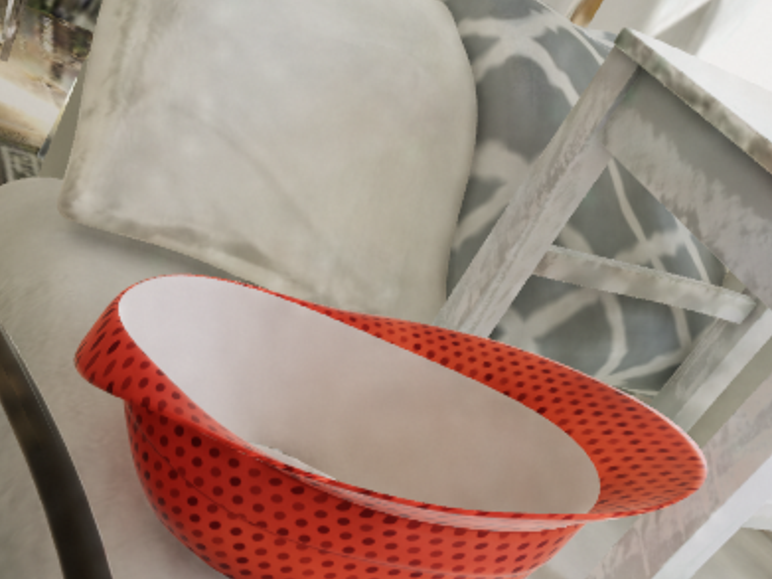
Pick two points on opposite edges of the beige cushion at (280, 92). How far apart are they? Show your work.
True size ≈ 30.5 cm
Endpoints: (91, 50), (475, 137)
Size in pixels = √((475 - 91)² + (137 - 50)²) = 394 px
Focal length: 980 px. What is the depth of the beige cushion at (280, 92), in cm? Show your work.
Distance from the camera = focal length · true size / size in pixels = 980 · 30.5 / 394 = 75.9 cm
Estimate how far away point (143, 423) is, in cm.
38.2
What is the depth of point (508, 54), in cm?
79.0
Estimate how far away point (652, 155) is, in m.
0.574
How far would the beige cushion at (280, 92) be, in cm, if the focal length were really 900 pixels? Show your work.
Distance from the camera = focal length · true size / size in pixels = 900 · 30.5 / 394 = 69.7 cm
